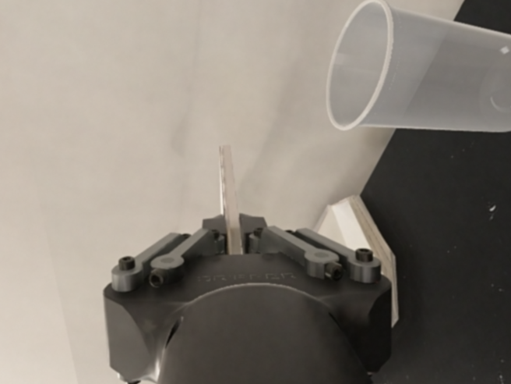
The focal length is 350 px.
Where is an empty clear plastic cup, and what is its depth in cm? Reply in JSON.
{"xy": [398, 90], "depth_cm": 19.9}
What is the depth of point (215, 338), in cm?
7.0
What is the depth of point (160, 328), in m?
0.097
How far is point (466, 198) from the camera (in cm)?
26.5
